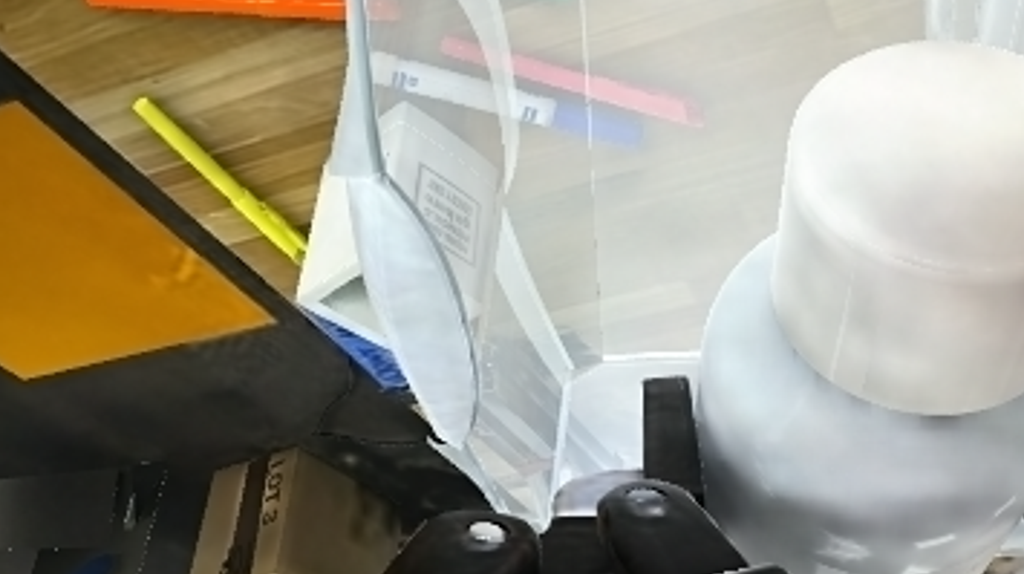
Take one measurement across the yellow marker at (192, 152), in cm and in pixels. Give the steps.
Actual size: about 7.5 cm
Endpoints: (138, 101), (241, 198)
Size in the image = sqrt((241 - 138)^2 + (198 - 101)^2) = 141 px
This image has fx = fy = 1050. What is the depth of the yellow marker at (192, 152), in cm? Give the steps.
Distance from the camera = focal length * actual size / size in the image = 1050 * 7.5 / 141 = 55.9 cm
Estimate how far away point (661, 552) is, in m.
0.11
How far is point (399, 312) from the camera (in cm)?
17.9
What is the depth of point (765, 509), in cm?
13.3
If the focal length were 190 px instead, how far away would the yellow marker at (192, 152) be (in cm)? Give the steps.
Distance from the camera = focal length * actual size / size in the image = 190 * 7.5 / 141 = 10.1 cm
